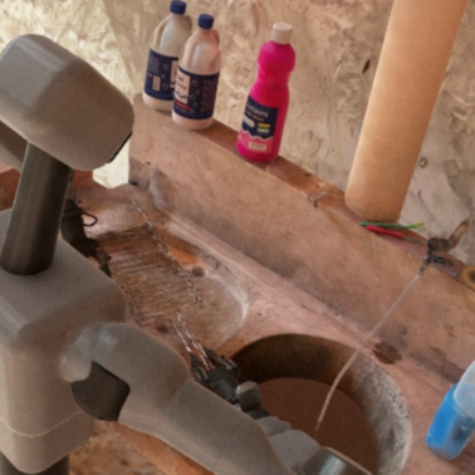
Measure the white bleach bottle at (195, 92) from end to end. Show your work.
Actual size ≈ 25.0 cm
Opposite edges: (191, 129), (204, 29)
Size in the image = √((204 − 191)² + (129 − 29)²) = 101 px
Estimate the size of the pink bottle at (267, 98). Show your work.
Actual size ≈ 28.9 cm
Opposite edges: (254, 161), (279, 44)
Size in the image = √((279 − 254)² + (161 − 44)²) = 120 px
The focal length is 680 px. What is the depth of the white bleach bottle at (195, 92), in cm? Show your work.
Distance from the camera = focal length × actual size ÷ size in the image = 680 × 25.0 ÷ 101 = 168.3 cm
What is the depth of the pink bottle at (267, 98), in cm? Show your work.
Distance from the camera = focal length × actual size ÷ size in the image = 680 × 28.9 ÷ 120 = 163.8 cm
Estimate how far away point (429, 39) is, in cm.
131.9
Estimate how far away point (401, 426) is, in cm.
148.4
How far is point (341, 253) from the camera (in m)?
1.604
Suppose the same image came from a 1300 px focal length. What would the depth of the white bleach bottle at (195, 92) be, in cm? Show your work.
Distance from the camera = focal length × actual size ÷ size in the image = 1300 × 25.0 ÷ 101 = 321.8 cm
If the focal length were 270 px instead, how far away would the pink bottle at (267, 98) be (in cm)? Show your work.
Distance from the camera = focal length × actual size ÷ size in the image = 270 × 28.9 ÷ 120 = 65.0 cm
